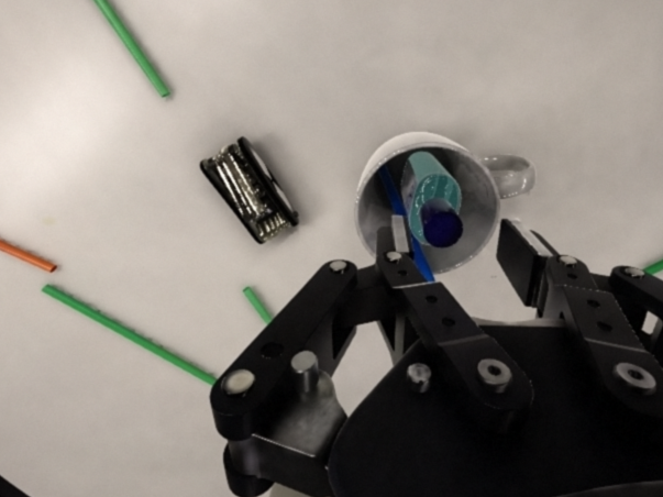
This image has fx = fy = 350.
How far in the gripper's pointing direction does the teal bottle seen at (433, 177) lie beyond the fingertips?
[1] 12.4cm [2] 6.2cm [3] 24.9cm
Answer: 2
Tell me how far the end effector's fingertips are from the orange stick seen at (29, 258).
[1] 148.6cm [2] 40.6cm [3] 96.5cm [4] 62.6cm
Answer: 2
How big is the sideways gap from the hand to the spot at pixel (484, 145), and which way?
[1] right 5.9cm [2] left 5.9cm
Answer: 1
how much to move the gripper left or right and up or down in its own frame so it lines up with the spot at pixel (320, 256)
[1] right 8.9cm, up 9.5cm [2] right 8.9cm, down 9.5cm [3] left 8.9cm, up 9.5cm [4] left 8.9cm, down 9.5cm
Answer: 4
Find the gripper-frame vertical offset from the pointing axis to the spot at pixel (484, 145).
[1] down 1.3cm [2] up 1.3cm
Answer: 2
